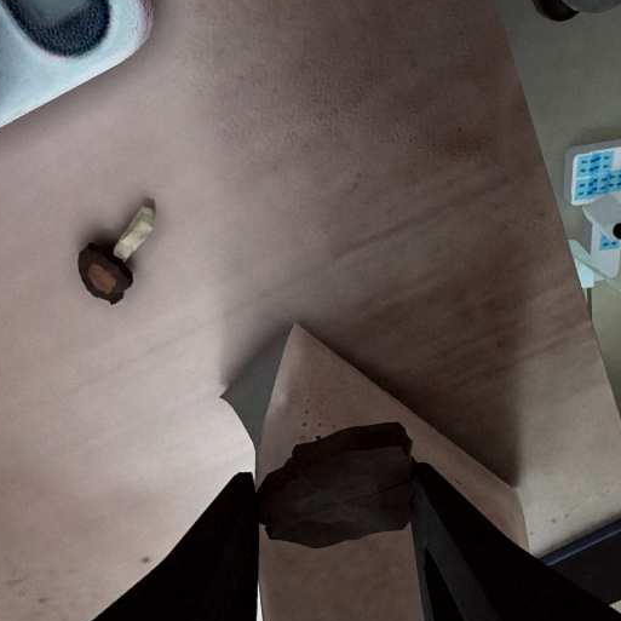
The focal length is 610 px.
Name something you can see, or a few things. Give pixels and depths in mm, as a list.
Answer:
- power strip (593, 160): 831 mm

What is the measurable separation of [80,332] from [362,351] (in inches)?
5.18

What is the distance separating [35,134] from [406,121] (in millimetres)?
140

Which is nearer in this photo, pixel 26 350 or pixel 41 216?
pixel 41 216

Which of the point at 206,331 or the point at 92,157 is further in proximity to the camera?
the point at 206,331

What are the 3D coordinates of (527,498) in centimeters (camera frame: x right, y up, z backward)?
(13.0, -11.2, -35.7)

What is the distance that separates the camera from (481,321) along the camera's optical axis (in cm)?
28.9

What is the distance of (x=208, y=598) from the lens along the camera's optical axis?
7.2cm

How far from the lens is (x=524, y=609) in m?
0.062

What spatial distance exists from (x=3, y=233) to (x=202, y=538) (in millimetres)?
216

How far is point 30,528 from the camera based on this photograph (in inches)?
13.93

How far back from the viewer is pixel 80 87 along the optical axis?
0.752 ft

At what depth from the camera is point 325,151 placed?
0.801 feet

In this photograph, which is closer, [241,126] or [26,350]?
[241,126]

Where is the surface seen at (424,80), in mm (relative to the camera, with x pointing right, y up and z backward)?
(43, 85, -231)

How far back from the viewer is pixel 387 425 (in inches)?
4.02

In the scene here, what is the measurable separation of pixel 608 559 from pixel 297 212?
12.00 inches

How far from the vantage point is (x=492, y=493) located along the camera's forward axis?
0.310 metres
